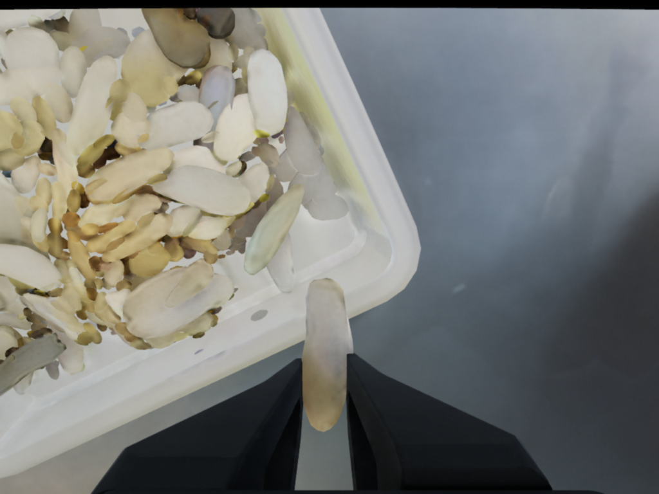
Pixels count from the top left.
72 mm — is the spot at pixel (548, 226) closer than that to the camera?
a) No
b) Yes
a
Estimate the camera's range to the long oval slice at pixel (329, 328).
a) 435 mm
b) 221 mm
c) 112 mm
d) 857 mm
c
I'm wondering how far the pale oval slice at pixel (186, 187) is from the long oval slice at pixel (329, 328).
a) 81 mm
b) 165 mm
a
